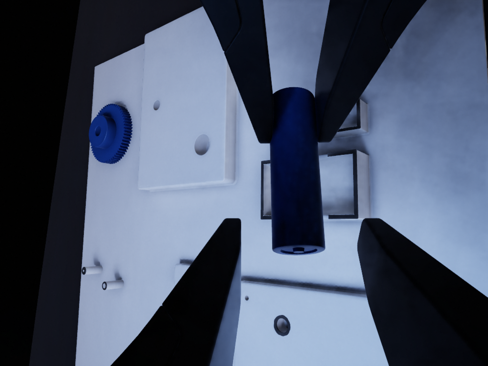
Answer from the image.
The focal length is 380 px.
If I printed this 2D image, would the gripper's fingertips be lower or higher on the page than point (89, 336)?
Higher.
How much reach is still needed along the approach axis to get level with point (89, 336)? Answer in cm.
16.9cm.
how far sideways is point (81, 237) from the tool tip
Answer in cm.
Left by 20.1cm.
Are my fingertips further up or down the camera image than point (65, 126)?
Down.
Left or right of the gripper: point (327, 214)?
Right.
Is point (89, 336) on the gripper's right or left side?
Left.
